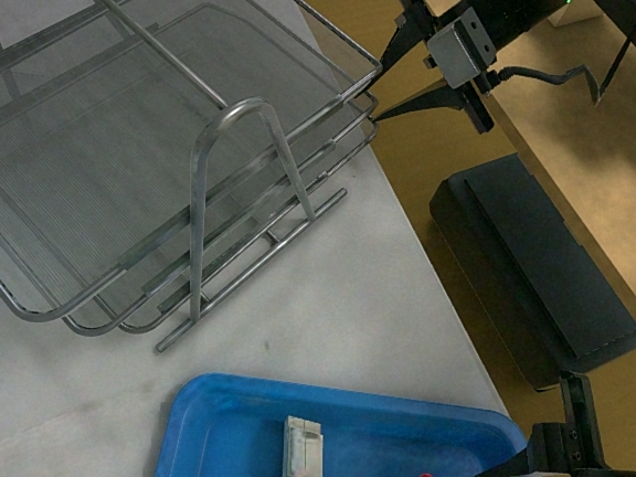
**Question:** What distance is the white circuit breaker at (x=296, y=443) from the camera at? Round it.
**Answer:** 37 cm.

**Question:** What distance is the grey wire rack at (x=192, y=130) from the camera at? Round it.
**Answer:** 38 cm.

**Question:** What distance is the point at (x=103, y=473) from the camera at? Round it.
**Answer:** 40 cm.

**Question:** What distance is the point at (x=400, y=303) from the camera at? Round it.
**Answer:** 48 cm.

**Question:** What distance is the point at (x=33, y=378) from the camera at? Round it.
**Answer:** 43 cm.

